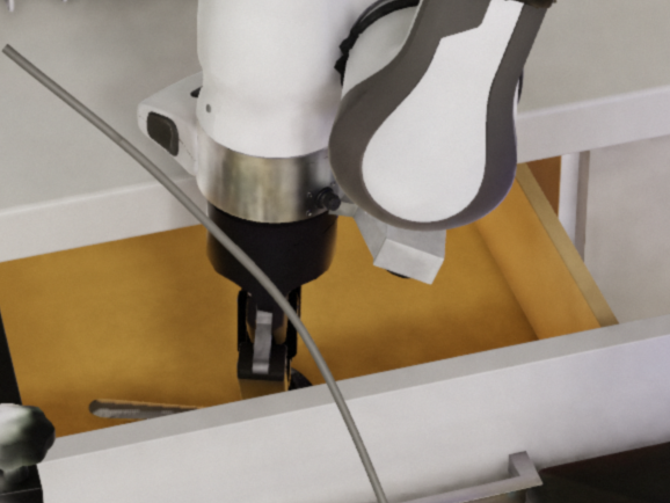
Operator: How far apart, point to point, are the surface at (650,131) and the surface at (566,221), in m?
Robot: 0.1 meters
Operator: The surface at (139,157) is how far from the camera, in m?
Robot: 1.6 meters
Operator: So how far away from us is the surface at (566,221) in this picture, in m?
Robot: 2.3 meters
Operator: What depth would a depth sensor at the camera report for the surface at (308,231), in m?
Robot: 2.0 meters
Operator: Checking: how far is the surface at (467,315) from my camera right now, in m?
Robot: 2.2 meters
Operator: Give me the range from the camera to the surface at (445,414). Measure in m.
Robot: 2.0 meters
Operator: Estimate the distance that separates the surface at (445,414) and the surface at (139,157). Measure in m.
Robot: 0.4 meters
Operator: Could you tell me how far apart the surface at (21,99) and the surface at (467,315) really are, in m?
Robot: 0.3 meters
